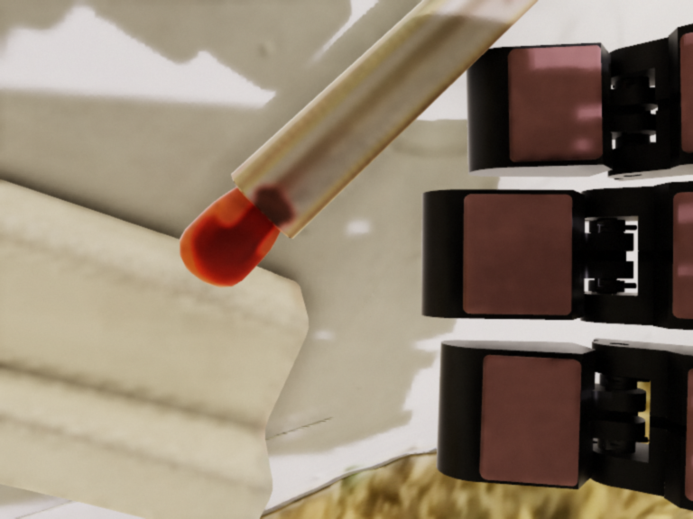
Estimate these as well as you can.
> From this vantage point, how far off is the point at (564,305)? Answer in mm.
111 mm
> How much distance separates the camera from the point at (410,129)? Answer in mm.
176 mm
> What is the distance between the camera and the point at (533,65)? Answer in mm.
120 mm
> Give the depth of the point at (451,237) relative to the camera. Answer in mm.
115 mm
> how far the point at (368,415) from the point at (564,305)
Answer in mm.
128 mm
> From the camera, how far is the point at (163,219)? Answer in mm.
168 mm
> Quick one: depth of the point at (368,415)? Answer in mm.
224 mm
